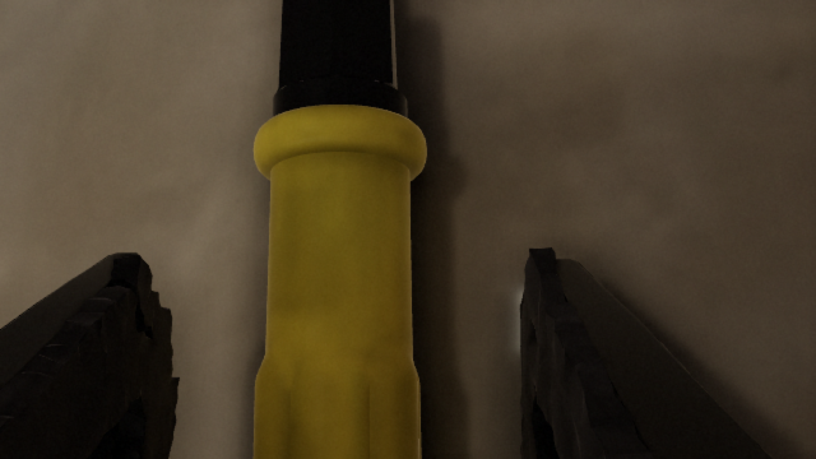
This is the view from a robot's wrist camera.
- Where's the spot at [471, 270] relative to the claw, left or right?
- Right
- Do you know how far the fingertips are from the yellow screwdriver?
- Around 21 mm
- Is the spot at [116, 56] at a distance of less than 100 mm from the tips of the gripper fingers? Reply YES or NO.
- YES
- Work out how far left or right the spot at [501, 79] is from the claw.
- Right: 17 mm
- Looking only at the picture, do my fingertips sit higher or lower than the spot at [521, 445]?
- Higher
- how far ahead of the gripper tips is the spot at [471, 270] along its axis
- Around 9 mm
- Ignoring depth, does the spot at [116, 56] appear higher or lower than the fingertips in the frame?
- Higher
